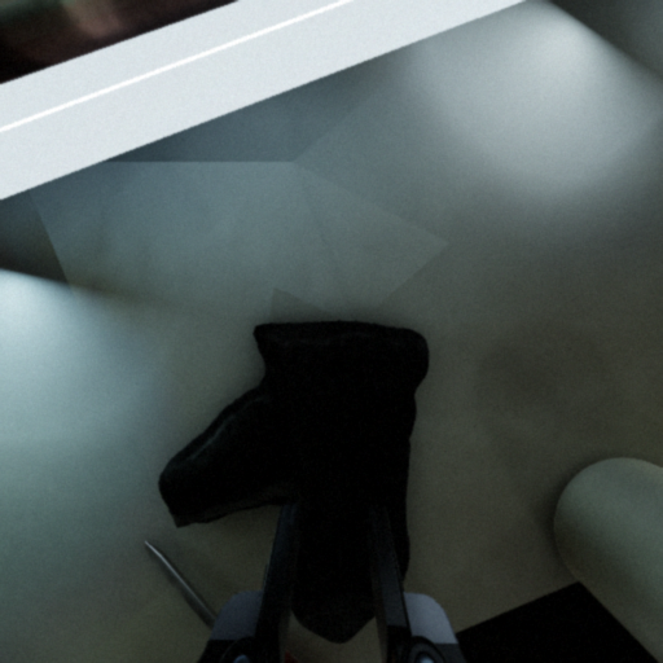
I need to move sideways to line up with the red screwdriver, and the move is 0.092 m to the left.
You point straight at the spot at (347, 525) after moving 0.009 m to the right and 0.034 m down.
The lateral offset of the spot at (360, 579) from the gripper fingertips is 0.016 m to the right.
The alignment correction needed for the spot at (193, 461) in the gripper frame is 0.070 m to the left and 0.014 m up.
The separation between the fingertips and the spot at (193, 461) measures 0.073 m.
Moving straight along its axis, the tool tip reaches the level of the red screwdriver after 0.018 m.
